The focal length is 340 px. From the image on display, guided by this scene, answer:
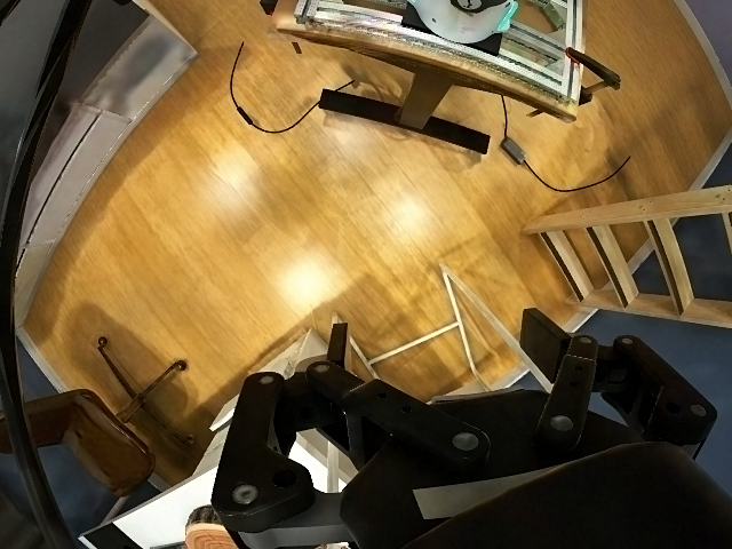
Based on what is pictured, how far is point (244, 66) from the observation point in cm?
113.7

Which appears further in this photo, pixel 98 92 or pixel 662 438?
pixel 98 92

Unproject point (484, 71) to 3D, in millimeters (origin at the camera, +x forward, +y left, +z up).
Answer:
(509, -214, 367)

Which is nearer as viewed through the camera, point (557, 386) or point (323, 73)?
point (557, 386)

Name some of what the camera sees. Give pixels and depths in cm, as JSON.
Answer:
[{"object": "white-framed rack", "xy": [494, 321], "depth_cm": 75.6}, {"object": "brown chair", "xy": [105, 430], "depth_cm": 94.6}, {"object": "ladder", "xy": [565, 255], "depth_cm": 119.5}]

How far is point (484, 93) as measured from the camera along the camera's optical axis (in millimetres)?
1167

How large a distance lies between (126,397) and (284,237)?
130.2 cm

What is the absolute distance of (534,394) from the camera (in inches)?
3.55

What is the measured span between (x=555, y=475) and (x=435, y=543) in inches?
0.75

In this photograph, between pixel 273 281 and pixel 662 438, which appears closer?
pixel 662 438

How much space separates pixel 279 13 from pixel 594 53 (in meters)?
1.506

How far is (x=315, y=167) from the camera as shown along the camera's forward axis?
4.035 feet

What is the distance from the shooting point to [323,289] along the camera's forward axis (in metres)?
1.326

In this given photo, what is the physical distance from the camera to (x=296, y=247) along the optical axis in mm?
1291

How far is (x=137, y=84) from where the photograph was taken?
0.964 meters

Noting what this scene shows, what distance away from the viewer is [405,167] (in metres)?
1.232

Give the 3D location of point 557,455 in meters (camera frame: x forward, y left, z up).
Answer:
(0.064, -0.046, -0.044)

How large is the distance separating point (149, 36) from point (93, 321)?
1.392 m
